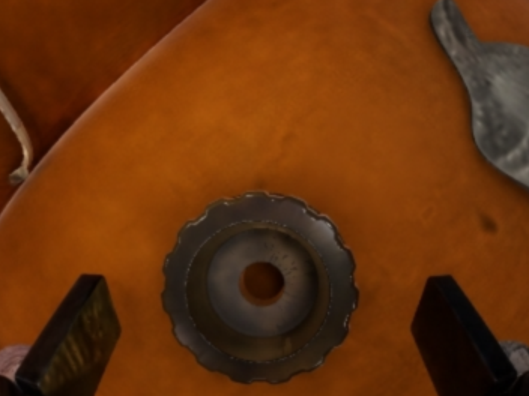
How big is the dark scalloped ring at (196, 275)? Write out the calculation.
Real size ≈ 5.6 cm
Edge pixels: (163, 283), (359, 292)
Size in pixels = sqrt((359 - 163)^2 + (292 - 283)^2) = 196 px
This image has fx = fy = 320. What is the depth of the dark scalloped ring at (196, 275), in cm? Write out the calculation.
Distance = focal length * real size / size in pixels = 320 * 5.6 / 196 = 9.1 cm
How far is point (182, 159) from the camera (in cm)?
12.7
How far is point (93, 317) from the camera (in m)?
0.07
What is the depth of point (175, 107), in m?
0.13
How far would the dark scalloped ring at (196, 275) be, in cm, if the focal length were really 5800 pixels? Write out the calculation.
Distance = focal length * real size / size in pixels = 5800 * 5.6 / 196 = 165.7 cm
